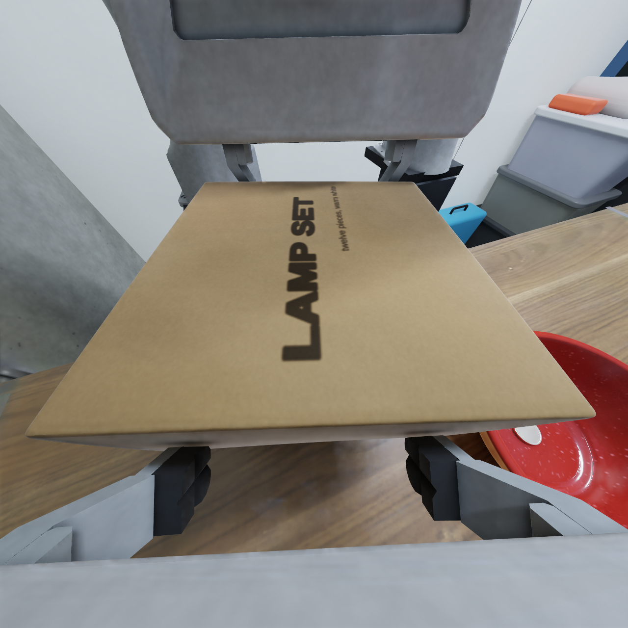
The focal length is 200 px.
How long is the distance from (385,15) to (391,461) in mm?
293

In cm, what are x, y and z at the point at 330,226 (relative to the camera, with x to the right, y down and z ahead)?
(0.9, -4.6, 10.4)

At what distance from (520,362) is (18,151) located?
3.567 ft

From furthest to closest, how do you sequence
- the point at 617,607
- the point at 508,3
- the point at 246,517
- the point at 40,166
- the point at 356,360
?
1. the point at 40,166
2. the point at 246,517
3. the point at 508,3
4. the point at 356,360
5. the point at 617,607

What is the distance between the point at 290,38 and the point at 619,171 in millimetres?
1880

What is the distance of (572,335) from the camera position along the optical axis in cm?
25.2

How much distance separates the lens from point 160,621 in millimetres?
23

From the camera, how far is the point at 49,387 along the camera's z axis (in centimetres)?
21.2

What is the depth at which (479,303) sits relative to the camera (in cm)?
7.4

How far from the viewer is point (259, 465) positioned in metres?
0.176

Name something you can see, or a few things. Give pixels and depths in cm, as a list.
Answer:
- cardboard box (239, 326): 6.8 cm

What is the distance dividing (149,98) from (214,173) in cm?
26.2

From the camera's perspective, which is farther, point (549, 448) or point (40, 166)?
point (40, 166)

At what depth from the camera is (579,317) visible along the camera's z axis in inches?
10.57

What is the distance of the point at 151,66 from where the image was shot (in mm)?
102

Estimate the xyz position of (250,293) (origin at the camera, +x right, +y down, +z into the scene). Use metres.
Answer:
(-0.024, -0.008, 0.076)

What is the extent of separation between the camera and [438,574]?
2.7cm

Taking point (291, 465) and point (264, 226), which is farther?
point (291, 465)
